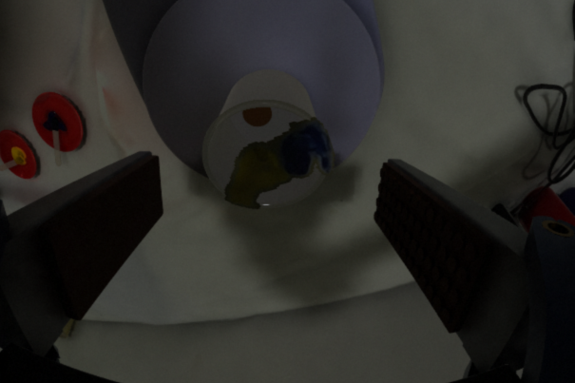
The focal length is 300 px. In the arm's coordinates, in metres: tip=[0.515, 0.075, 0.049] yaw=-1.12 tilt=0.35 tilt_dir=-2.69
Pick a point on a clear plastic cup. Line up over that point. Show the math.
Clear plastic cup: at (270, 161)
Where the gripper would land: (270, 140)
Offset right in the image ≈ 0.000 m
Offset up in the image ≈ -0.010 m
Image right, in the arm's axes = (cos(yaw), sin(yaw)) = (cos(-1.12), sin(-1.12)) = (0.436, -0.900)
Image up, in the arm's axes = (-sin(yaw), cos(yaw)) = (0.900, 0.436)
Move = offset right × image right + offset up × image up = 0.000 × (0.436, -0.900) + (-0.010) × (0.900, 0.436) = (-0.009, -0.004) m
Goal = tip + move = (0.515, 0.075) + (-0.009, -0.004) = (0.506, 0.071) m
Distance to move = √((-0.009)² + (-0.004)²) = 0.010 m
Lined up before moving (within 0.02 m)? 0.010 < 0.02, so yes
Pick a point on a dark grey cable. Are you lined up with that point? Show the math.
Dark grey cable: at (561, 89)
Where the gripper would land: (270, 140)
Offset right in the image ≈ 0.240 m
Offset up in the image ≈ 0.025 m
Image right, in the arm's axes = (cos(yaw), sin(yaw)) = (cos(-1.12), sin(-1.12)) = (0.436, -0.900)
Image up, in the arm's axes = (-sin(yaw), cos(yaw)) = (0.900, 0.436)
Move = offset right × image right + offset up × image up = 0.240 × (0.436, -0.900) + 0.025 × (0.900, 0.436) = (0.127, -0.205) m
Goal = tip + move = (0.515, 0.075) + (0.127, -0.205) = (0.642, -0.130) m
Distance to move = √(0.127² + (-0.205)²) = 0.241 m
Lined up (within 0.02 m)? 0.241 ≥ 0.02, so no
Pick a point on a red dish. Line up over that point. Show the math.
Red dish: at (50, 105)
Where the gripper would land: (270, 140)
Offset right in the image ≈ -0.194 m
Offset up in the image ≈ -0.020 m (measured in the arm's xy plane; from this camera angle, the point appears above the landing spot)
Image right, in the arm's axes = (cos(yaw), sin(yaw)) = (cos(-1.12), sin(-1.12)) = (0.436, -0.900)
Image up, in the arm's axes = (-sin(yaw), cos(yaw)) = (0.900, 0.436)
Move = offset right × image right + offset up × image up = -0.194 × (0.436, -0.900) + (-0.020) × (0.900, 0.436) = (-0.103, 0.166) m
Goal = tip + move = (0.515, 0.075) + (-0.103, 0.166) = (0.412, 0.241) m
Distance to move = √((-0.103)² + 0.166²) = 0.195 m
Lined up before moving (within 0.02 m)? 0.195 ≥ 0.02, so no
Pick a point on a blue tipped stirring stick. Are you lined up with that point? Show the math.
Blue tipped stirring stick: at (58, 159)
Where the gripper would land: (270, 140)
Offset right in the image ≈ -0.199 m
Offset up in the image ≈ -0.072 m
Image right, in the arm's axes = (cos(yaw), sin(yaw)) = (cos(-1.12), sin(-1.12)) = (0.436, -0.900)
Image up, in the arm's axes = (-sin(yaw), cos(yaw)) = (0.900, 0.436)
Move = offset right × image right + offset up × image up = -0.199 × (0.436, -0.900) + (-0.072) × (0.900, 0.436) = (-0.152, 0.148) m
Goal = tip + move = (0.515, 0.075) + (-0.152, 0.148) = (0.363, 0.223) m
Distance to move = √((-0.152)² + 0.148²) = 0.212 m
Lined up (within 0.02 m)? 0.212 ≥ 0.02, so no
